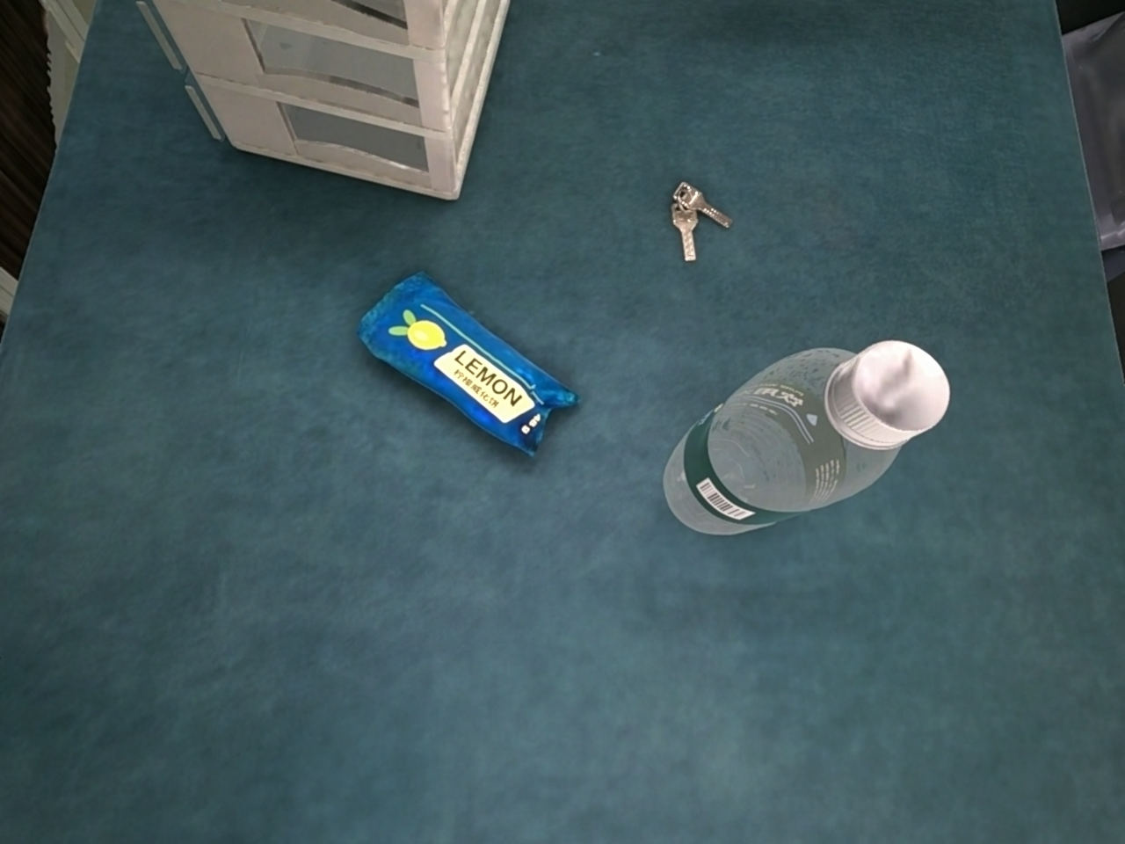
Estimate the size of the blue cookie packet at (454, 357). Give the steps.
Real span ≈ 12.3 cm
Endpoints: (381, 299), (543, 428)
Span in the image = √((543 − 381)² + (428 − 299)²) = 207 px
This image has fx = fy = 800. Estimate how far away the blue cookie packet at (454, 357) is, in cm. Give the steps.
Distance = focal length × real span ÷ span in the image = 800 × 12.3 ÷ 207 = 47.5 cm
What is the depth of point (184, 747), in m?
0.406
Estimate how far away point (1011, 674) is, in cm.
46.1
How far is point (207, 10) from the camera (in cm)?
40.1
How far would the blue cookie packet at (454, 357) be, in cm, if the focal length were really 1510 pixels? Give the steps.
Distance = focal length × real span ÷ span in the image = 1510 × 12.3 ÷ 207 = 89.7 cm
